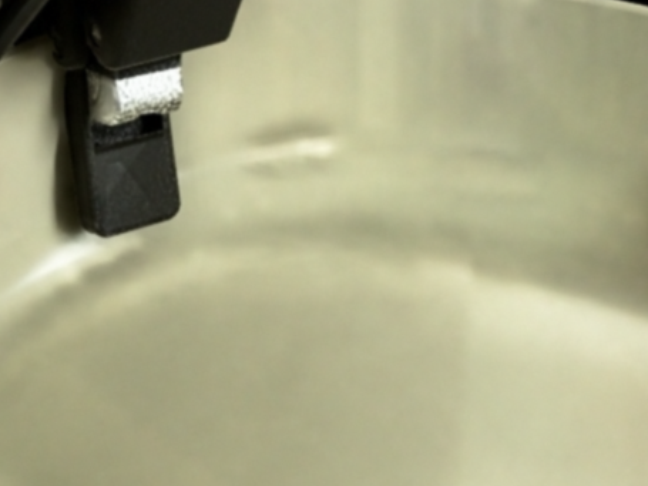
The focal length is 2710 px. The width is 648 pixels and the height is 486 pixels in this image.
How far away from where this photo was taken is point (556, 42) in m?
0.597

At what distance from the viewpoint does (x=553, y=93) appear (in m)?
0.604

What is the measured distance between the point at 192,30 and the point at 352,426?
0.088 m

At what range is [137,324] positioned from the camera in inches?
22.87

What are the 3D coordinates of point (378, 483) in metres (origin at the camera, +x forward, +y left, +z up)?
(0.549, -0.011, -0.049)

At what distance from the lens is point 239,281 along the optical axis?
59.5cm

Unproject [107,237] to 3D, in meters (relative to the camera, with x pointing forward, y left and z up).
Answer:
(0.580, 0.046, 0.001)

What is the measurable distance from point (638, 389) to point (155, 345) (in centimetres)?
10.3

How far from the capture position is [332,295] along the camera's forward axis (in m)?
0.594

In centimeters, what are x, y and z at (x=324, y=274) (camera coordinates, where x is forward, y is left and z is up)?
(59.9, 0.0, -0.7)

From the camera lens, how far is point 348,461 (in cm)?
55.4

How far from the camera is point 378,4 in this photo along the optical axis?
23.29 inches

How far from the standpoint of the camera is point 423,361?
1.901 feet

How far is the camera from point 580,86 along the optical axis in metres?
0.602

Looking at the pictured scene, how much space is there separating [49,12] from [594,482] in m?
0.148
